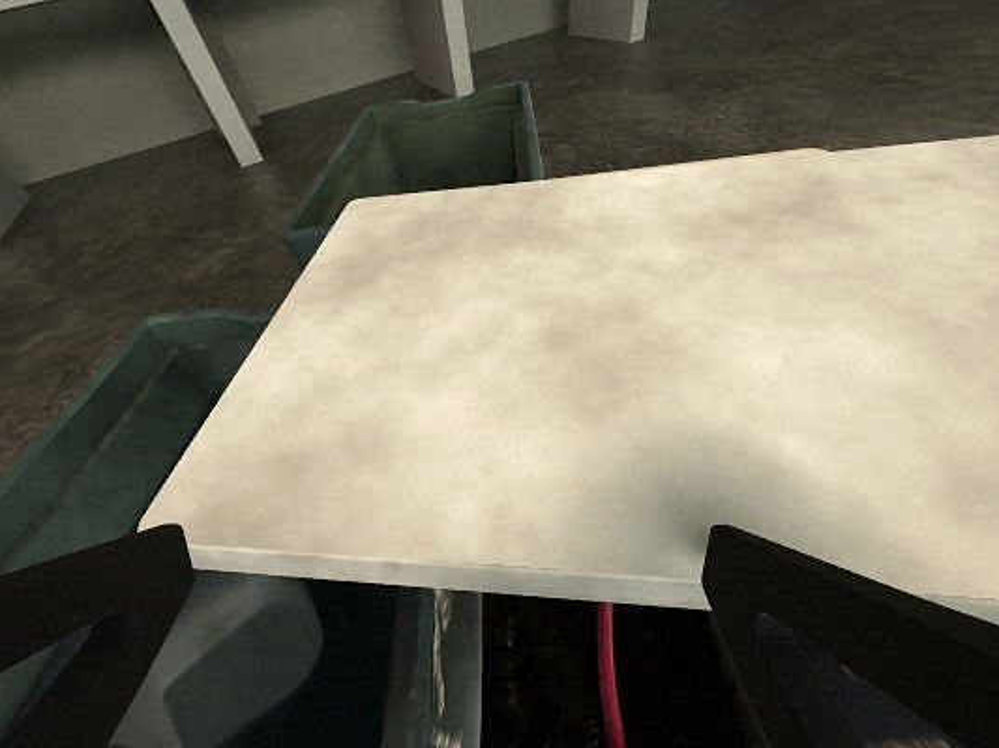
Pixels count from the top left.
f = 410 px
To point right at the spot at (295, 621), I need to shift six inches left and ten inches down.
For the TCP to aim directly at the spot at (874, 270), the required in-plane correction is nine inches right and two inches up.
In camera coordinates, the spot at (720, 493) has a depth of seven inches.
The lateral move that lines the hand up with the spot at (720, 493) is four inches right.
